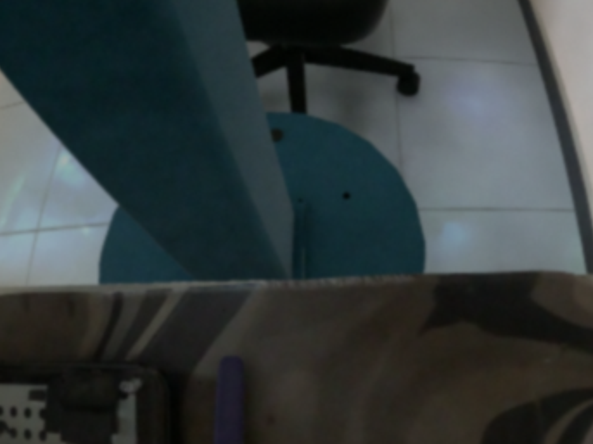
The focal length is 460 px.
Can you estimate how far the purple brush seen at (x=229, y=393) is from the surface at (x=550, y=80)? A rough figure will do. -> 126 cm.
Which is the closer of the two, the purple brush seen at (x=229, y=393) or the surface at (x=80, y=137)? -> The purple brush seen at (x=229, y=393).
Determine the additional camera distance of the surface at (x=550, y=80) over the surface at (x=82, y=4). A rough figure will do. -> 88 cm.
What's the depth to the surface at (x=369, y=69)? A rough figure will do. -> 113 cm.
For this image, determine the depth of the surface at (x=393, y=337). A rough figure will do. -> 19 cm.
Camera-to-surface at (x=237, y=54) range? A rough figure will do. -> 39 cm.
